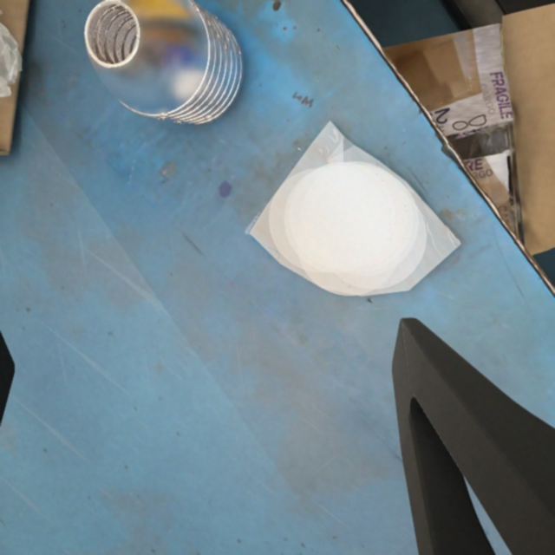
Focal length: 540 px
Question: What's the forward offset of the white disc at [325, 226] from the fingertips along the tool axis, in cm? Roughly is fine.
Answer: 21cm

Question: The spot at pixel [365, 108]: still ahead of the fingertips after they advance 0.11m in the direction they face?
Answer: Yes

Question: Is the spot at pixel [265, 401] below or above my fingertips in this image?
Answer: Below

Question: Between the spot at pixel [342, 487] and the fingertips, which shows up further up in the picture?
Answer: The fingertips

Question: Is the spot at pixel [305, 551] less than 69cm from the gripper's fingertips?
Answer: Yes

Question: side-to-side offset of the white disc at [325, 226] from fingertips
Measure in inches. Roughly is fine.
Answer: 2in to the right

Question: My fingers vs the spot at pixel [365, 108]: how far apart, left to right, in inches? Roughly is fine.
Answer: 3in to the right

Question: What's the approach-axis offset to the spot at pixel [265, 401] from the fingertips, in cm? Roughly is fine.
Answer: 18cm

